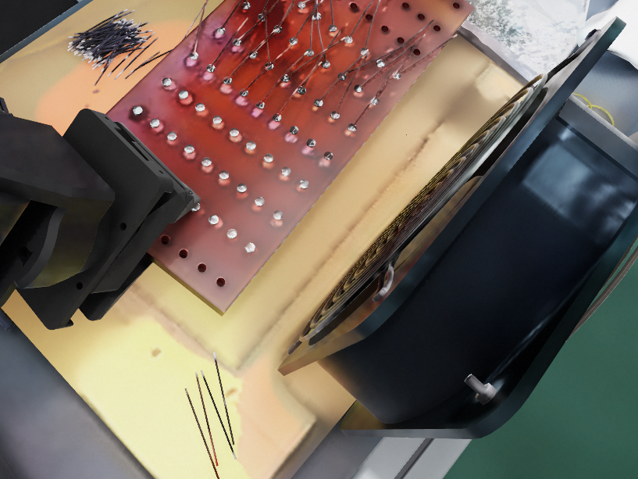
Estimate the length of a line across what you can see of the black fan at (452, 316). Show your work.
True size ≈ 21.1 cm
Opposite edges: (355, 436), (610, 124)
Size in pixels = √((610 − 355)² + (436 − 124)²) = 403 px
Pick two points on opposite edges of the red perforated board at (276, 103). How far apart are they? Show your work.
True size ≈ 14.9 cm
Opposite edges: (190, 32), (348, 163)
Size in pixels = √((348 − 190)² + (163 − 32)²) = 205 px
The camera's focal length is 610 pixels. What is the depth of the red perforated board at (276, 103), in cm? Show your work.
Distance from the camera = focal length × true size ÷ size in pixels = 610 × 14.9 ÷ 205 = 44.3 cm
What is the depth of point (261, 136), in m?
0.423
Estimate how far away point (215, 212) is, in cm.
40.0
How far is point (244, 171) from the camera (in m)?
0.412
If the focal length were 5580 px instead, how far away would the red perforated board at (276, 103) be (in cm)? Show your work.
Distance from the camera = focal length × true size ÷ size in pixels = 5580 × 14.9 ÷ 205 = 405.6 cm
